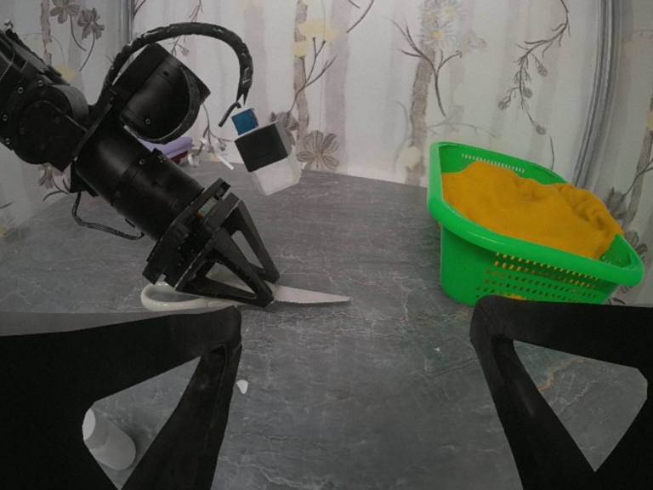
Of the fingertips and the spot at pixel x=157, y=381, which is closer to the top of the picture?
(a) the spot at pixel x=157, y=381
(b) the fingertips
b
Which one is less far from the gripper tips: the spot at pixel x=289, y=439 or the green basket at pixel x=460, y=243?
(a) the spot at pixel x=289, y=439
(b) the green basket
a
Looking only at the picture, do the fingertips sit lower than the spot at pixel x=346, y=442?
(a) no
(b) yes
a
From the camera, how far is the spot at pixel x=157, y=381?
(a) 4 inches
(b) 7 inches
b
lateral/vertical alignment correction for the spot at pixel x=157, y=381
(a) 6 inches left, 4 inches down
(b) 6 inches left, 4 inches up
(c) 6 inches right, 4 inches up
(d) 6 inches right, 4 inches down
a
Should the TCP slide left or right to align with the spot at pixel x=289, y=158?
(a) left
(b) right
a
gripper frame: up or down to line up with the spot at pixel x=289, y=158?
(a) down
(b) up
b
